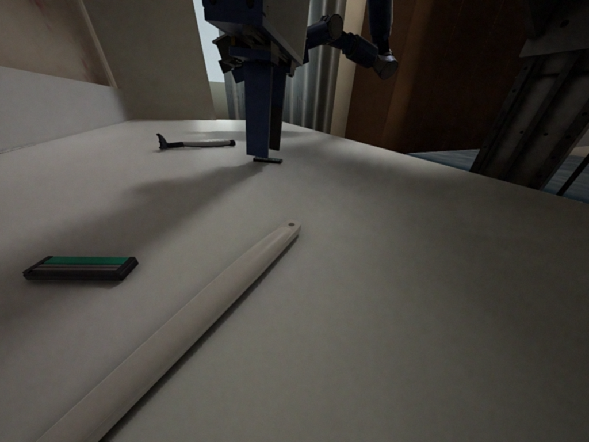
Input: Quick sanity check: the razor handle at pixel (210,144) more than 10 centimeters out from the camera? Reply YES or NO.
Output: YES.
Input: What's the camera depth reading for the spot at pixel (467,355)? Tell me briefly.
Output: 6.2 centimeters.
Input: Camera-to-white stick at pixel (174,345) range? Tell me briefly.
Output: Roughly 5.4 centimeters.
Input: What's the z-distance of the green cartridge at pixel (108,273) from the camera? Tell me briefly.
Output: About 8.0 centimeters.
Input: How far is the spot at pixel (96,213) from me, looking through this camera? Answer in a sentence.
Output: It's 12.8 centimeters away.
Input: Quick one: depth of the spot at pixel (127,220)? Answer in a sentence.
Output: It's about 12.2 centimeters away.
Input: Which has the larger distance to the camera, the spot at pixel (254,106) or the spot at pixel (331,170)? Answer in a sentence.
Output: The spot at pixel (331,170) is further away.
